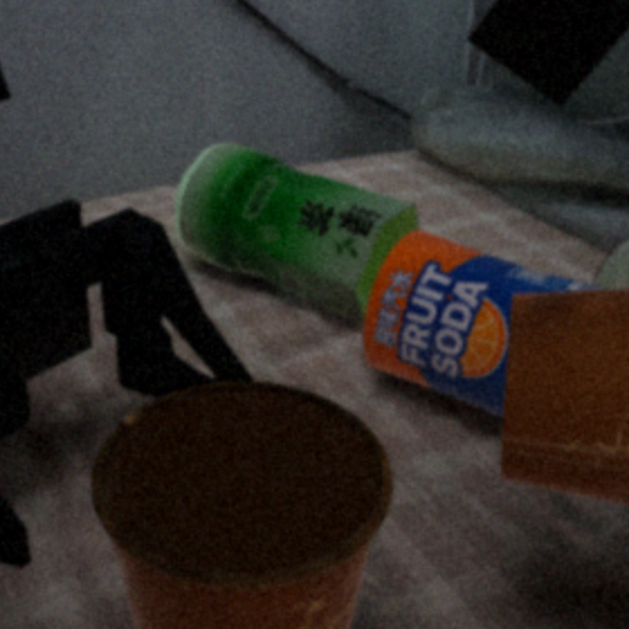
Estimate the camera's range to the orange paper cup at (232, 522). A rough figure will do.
Approximately 10in.
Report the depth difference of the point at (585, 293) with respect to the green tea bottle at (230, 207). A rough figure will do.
Approximately -8in.
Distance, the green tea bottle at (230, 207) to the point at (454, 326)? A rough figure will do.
Approximately 6in.
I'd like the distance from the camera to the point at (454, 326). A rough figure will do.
Approximately 14in.
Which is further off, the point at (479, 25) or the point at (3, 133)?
The point at (3, 133).
